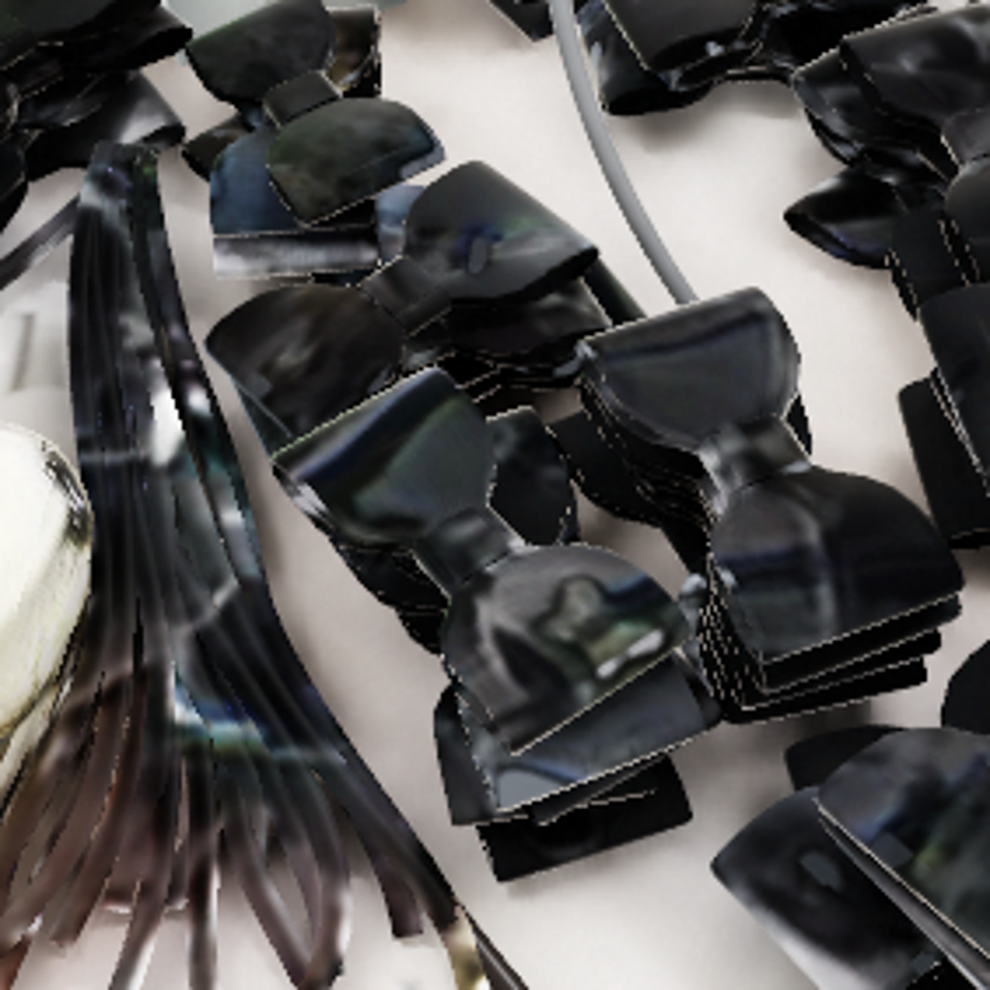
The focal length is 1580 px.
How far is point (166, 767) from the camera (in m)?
0.248
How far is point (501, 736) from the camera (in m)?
0.220
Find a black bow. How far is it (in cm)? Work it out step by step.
Location: (449, 260)
Edges: (238, 384), (545, 206)
Apparent size = √((545 − 238)² + (384 − 206)²) = 355 px
Actual size ≈ 6.4 cm
Distance = focal length × actual size / apparent size = 1580 × 6.4 / 355 = 28.5 cm
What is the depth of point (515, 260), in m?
0.274
